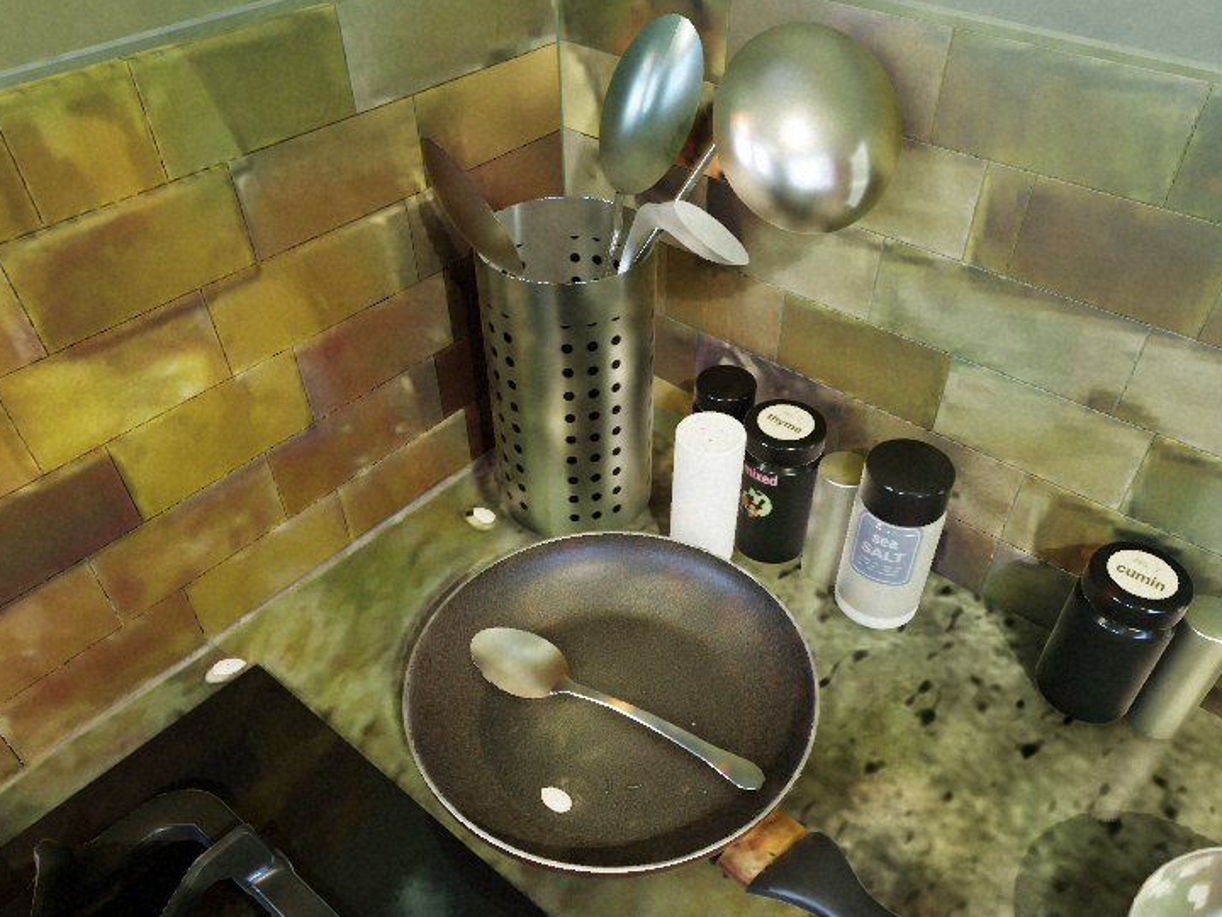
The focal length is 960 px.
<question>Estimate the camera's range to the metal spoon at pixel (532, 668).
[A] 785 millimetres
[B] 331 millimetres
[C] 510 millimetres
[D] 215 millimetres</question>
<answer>[C] 510 millimetres</answer>
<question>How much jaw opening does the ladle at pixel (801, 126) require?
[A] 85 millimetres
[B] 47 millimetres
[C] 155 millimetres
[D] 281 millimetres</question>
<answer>[A] 85 millimetres</answer>
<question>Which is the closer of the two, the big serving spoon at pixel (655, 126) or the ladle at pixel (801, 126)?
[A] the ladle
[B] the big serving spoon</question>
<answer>[A] the ladle</answer>
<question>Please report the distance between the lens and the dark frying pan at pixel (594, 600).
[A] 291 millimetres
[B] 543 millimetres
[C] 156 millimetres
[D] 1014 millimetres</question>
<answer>[B] 543 millimetres</answer>
